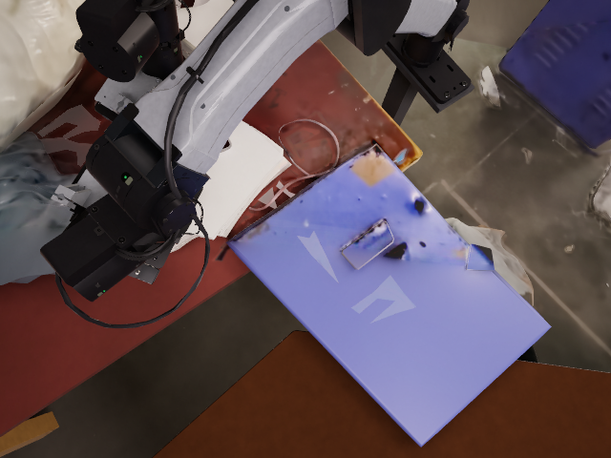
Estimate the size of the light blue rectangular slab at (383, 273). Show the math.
Physical span ≈ 38.1 cm
Edge pixels: (303, 189), (489, 384)
Apparent span = √((489 − 303)² + (384 − 189)²) = 269 px
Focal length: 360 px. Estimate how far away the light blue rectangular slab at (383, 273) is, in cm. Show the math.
Distance = focal length × physical span ÷ apparent span = 360 × 38.1 ÷ 269 = 51.0 cm
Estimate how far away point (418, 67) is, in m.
0.625
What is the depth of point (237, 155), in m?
0.561
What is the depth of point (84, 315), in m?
0.382
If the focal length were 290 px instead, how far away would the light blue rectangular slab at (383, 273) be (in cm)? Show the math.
Distance = focal length × physical span ÷ apparent span = 290 × 38.1 ÷ 269 = 41.1 cm
